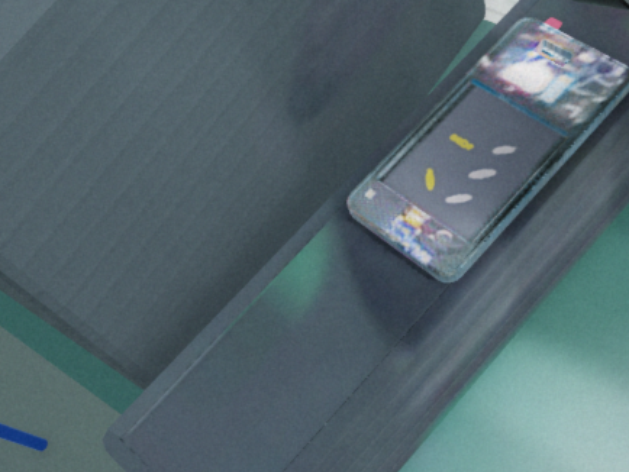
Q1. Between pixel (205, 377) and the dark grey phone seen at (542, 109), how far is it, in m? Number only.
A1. 0.257

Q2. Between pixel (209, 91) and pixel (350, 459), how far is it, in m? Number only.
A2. 0.227

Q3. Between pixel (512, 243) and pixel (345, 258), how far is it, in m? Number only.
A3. 0.099

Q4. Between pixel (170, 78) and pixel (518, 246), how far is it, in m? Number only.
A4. 0.221

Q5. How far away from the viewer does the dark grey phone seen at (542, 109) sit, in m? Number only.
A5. 0.524

